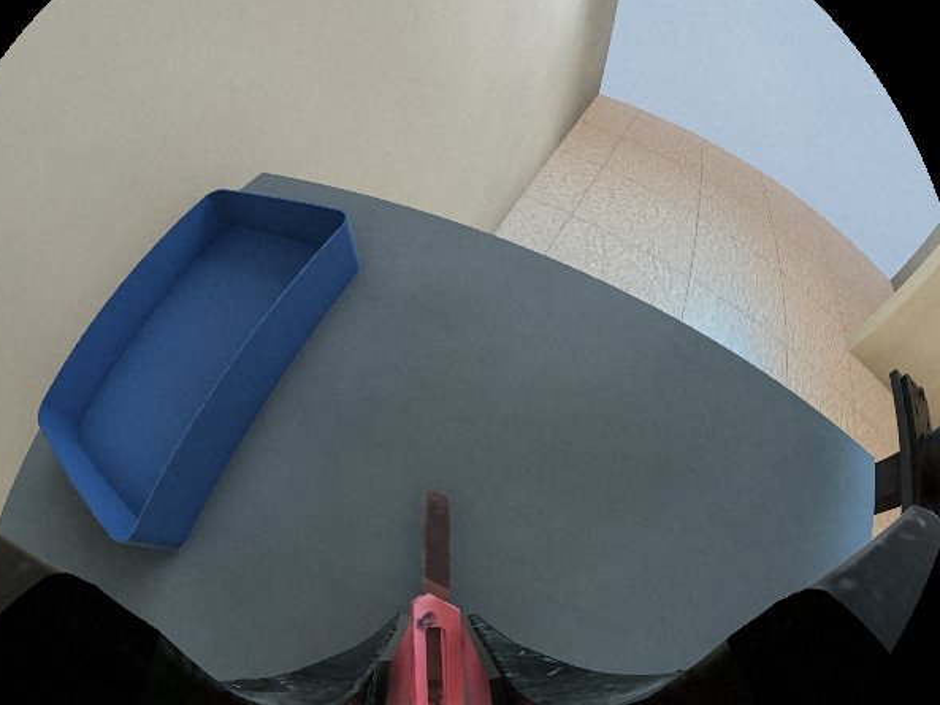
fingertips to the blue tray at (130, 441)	19.1 centimeters
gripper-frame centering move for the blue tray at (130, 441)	left: 17.6 centimeters, then up: 1.4 centimeters
